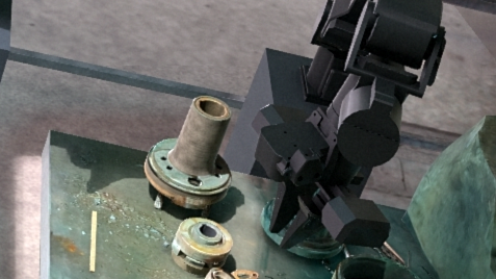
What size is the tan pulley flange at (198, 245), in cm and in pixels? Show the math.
Physical size ~ 5.7 cm
Opposite edges: (175, 235), (226, 258)
Size in pixels = sqrt((226 - 175)**2 + (258 - 235)**2) = 56 px
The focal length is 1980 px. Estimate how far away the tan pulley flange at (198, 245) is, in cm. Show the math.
Distance = focal length * physical size / size in pixels = 1980 * 5.7 / 56 = 201.5 cm
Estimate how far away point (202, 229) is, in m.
2.036
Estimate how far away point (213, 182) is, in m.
2.078
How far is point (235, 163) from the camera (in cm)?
245.0
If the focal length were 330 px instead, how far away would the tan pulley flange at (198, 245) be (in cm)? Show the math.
Distance = focal length * physical size / size in pixels = 330 * 5.7 / 56 = 33.6 cm
